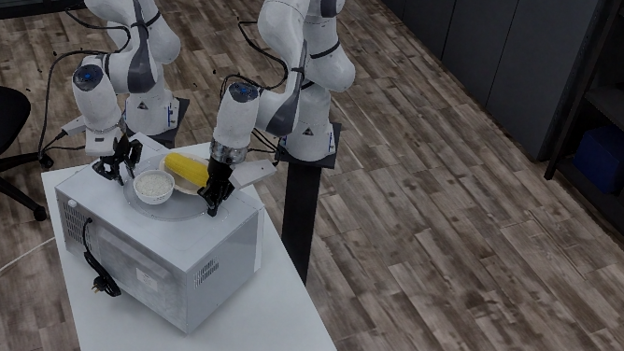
The yellow corn cob at (186, 168) is how far from the camera?
(A) 0.9 metres (B) 1.9 metres
Answer: B
Compute the depth of the white bowl at (152, 172) in camera coordinates.
(A) 3.0 metres (B) 1.9 metres
Answer: B
How far does the camera sit from the white microwave oven at (198, 272)?
(A) 1.1 metres (B) 1.8 metres
Answer: B
If I drew a straight line from the white bowl at (152, 172) to the surface at (531, 240), how long would it be?
(A) 0.5 metres (B) 4.1 metres (C) 1.0 metres (D) 2.0 metres
Answer: D
From this vantage point, how far off is the surface at (503, 341)?
(A) 4.2 metres (B) 2.0 metres (C) 2.9 metres (D) 6.0 metres
Answer: C
What's the straight distance from the white microwave oven at (198, 272) over to the yellow corn cob at (186, 168)?
(A) 0.4 metres (B) 0.3 metres
Answer: B
